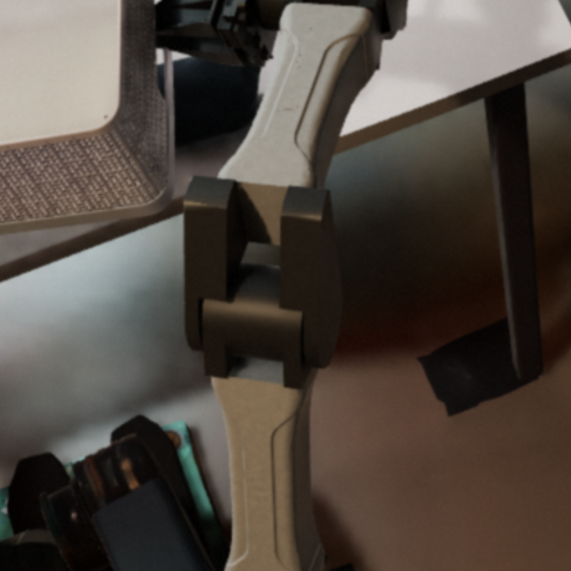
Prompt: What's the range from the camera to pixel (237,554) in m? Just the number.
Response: 1.06

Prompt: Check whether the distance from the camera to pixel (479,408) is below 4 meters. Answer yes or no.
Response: Yes.

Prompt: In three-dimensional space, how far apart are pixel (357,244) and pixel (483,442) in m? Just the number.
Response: 0.35

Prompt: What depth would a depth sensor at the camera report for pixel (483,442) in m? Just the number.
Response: 1.99

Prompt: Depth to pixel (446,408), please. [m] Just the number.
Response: 2.02

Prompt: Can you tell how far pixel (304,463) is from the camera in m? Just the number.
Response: 1.04

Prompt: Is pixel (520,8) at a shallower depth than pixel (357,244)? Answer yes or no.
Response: Yes.

